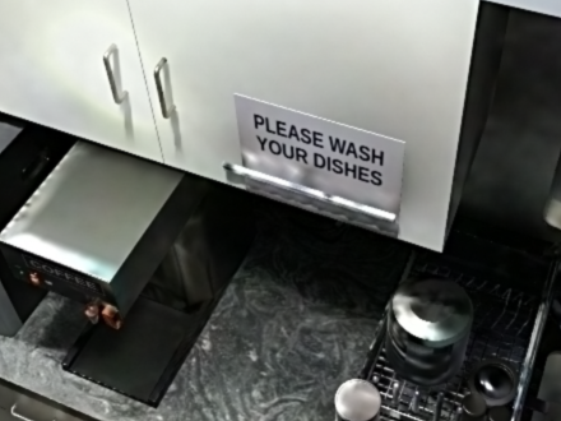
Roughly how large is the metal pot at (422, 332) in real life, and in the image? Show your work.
True size ≈ 21.1 cm
Edges: (422, 386), (435, 274)
Size in the image = sqrt((435 - 422)^2 + (386 - 274)^2) = 113 px
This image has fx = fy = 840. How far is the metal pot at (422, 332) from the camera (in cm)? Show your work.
Distance from the camera = focal length * true size / size in the image = 840 * 21.1 / 113 = 156.8 cm
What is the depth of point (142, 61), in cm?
125.4
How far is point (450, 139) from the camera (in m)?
1.109
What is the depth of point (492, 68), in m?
1.316
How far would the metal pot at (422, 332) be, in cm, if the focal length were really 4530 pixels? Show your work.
Distance from the camera = focal length * true size / size in the image = 4530 * 21.1 / 113 = 845.9 cm
